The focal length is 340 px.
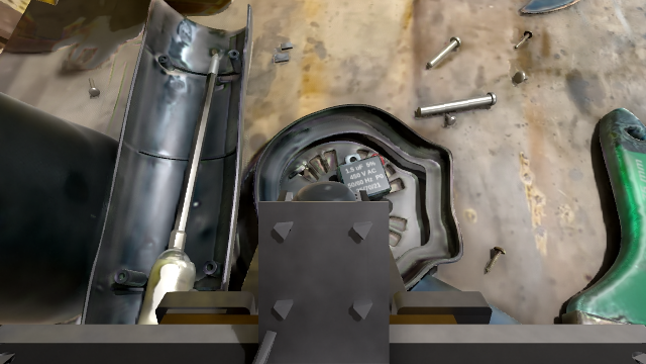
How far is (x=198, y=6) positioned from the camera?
0.925 feet

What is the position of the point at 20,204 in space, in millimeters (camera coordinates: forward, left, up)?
(129, 115, -9)

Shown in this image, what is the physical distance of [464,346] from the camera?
0.255 ft

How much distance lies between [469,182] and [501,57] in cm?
11.2

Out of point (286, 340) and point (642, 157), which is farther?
point (642, 157)

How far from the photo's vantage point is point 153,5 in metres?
0.225

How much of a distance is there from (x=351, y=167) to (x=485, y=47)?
0.156 m

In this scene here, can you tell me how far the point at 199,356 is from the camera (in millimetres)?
75

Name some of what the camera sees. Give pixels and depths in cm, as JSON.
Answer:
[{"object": "metal bolt", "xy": [457, 42], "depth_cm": 26.1}, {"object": "metal pin", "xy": [449, 105], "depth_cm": 24.0}, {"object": "black cover plate", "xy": [268, 186], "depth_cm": 21.0}, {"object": "long screwdriver", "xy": [167, 273], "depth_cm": 17.6}]

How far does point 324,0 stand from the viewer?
285 millimetres

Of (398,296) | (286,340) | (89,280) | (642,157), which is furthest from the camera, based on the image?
(642,157)

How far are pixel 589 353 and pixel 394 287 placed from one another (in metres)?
0.051

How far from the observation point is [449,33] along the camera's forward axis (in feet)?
0.895

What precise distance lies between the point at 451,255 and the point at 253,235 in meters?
0.118

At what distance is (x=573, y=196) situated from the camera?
0.734ft

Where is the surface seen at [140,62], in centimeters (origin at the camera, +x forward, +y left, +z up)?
(21.4, 11.4, 7.5)

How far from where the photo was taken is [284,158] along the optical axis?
0.221 metres
